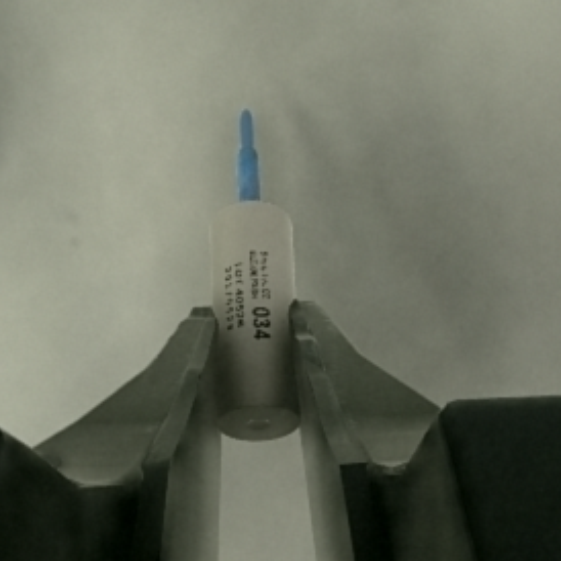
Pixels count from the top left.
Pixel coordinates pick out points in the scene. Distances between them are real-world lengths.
Measured point to point, point (82, 342) and point (287, 310) are nine centimetres apart.
The estimated depth of point (523, 62) from the camera is twenty centimetres.
Depth-wise, of point (494, 318) and point (195, 498), the nearer is point (195, 498).
In this image, the depth of point (359, 1) is roughly nineteen centimetres.
Of point (287, 310) and point (82, 342), the shallower in depth is point (287, 310).
Along the camera's viewing axis, point (344, 99) is twenty centimetres out.
